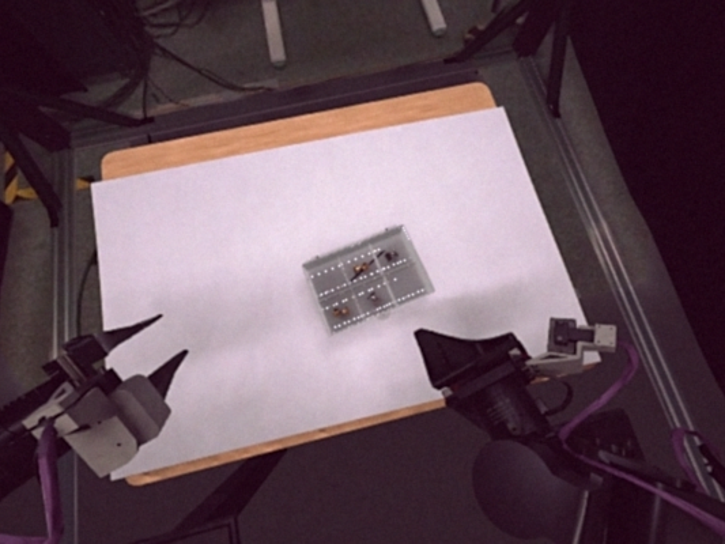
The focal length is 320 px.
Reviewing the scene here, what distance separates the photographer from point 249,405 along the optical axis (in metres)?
0.507

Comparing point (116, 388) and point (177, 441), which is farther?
point (177, 441)

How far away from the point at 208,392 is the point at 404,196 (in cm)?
47.0

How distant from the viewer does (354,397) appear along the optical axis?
0.508m

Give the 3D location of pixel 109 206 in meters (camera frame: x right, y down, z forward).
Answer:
(-0.461, -0.122, 0.590)

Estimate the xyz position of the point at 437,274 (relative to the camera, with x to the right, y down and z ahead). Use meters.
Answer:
(0.132, 0.003, 0.553)

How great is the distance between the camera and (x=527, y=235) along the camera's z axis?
0.567 meters

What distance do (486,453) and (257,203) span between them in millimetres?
523

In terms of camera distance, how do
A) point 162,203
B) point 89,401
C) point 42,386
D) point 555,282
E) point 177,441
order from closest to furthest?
1. point 89,401
2. point 42,386
3. point 177,441
4. point 555,282
5. point 162,203

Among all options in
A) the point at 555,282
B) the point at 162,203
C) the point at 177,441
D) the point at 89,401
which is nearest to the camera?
the point at 89,401

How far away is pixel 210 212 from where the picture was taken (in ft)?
1.917

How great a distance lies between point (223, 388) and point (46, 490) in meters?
0.362

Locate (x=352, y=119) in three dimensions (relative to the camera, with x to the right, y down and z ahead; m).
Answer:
(-0.018, -0.315, 0.654)

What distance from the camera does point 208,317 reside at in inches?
21.27

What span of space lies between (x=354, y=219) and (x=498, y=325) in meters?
0.310

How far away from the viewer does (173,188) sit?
59.7 centimetres

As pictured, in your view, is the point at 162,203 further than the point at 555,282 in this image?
Yes

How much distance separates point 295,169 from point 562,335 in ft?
1.660

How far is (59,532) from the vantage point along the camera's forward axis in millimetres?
172

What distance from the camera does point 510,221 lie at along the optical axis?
57.4 cm

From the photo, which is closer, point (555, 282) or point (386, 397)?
point (386, 397)

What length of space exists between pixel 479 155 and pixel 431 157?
92 mm

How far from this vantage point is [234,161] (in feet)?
1.996
